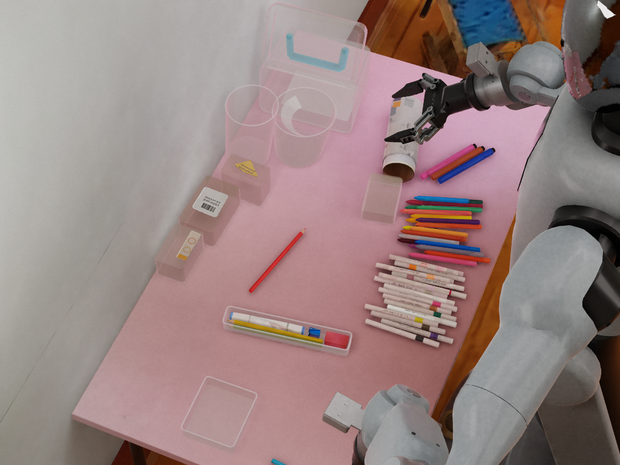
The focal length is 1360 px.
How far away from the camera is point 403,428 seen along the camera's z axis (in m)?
1.69

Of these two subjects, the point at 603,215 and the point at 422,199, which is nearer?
the point at 603,215

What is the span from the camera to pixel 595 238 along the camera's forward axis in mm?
1650

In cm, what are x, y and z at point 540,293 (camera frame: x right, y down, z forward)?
(26.7, 7.0, 158.0)

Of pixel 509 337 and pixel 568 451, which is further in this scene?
pixel 568 451

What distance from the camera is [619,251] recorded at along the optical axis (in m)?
1.66

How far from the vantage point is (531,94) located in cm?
224.8

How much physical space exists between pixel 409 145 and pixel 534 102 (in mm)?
317

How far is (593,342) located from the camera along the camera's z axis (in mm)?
1977

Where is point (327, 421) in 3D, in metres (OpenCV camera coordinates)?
(0.026, 0.270, 1.949)

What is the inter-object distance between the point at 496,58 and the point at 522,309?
1843 mm

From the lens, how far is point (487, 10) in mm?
3170

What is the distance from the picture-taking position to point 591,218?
164.1cm

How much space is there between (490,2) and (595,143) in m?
1.58

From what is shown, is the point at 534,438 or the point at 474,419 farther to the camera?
the point at 534,438

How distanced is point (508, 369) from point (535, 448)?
2.904 ft

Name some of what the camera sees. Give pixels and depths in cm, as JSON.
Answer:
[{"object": "translucent box", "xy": [249, 178], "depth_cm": 246.9}, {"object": "clear container", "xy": [298, 133], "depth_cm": 248.4}, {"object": "clear plastic box", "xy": [218, 428], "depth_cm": 224.8}]

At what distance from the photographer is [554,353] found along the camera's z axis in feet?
5.18
